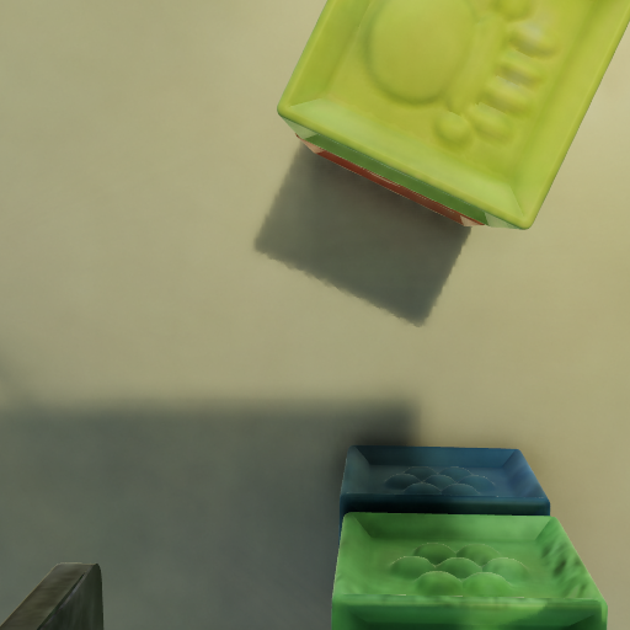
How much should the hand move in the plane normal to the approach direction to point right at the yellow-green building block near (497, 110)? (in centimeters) Right by 2.4 cm, up by 8.5 cm.
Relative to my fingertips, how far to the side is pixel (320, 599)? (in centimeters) Left by 1.8 cm.
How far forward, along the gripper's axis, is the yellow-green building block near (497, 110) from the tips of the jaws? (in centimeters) 2.8 cm.
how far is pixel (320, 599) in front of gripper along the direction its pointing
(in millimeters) 132 mm.
